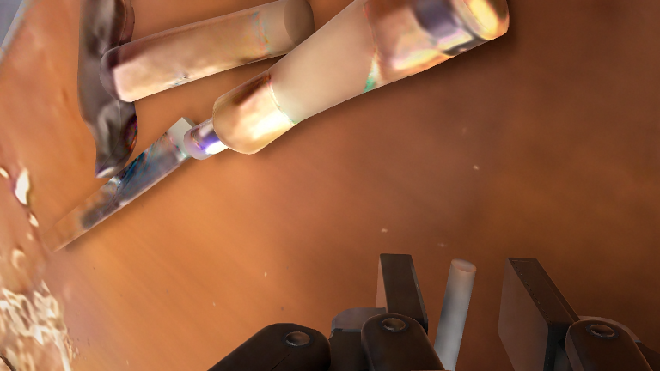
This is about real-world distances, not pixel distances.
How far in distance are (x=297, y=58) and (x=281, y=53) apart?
0.097 ft

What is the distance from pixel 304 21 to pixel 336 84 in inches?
1.61

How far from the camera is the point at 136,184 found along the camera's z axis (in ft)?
1.148

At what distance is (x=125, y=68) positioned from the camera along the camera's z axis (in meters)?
0.338

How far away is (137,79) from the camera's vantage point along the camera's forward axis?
13.27 inches

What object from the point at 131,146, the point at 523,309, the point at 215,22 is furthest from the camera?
the point at 131,146

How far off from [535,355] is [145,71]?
253mm

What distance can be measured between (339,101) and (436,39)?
5.8cm

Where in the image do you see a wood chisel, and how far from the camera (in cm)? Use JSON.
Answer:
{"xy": [372, 55], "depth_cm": 23.0}

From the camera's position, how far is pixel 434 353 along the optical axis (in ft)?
0.380

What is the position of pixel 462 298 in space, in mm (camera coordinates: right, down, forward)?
(31, 27, 154)

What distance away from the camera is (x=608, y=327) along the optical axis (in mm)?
125

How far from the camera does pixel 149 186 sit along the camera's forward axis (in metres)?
0.347

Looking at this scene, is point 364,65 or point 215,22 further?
point 215,22

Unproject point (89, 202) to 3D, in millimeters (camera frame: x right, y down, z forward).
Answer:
(-139, 10, 377)

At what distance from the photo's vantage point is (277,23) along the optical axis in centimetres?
26.8

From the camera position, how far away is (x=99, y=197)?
1.216ft
